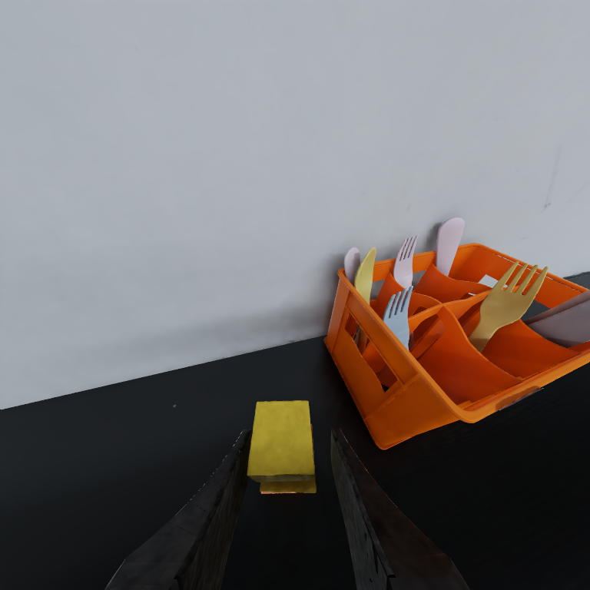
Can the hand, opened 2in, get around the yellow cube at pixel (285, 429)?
Yes.
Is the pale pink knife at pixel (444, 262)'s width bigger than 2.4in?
No.
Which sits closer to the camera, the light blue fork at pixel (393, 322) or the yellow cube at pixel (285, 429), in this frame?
The yellow cube.
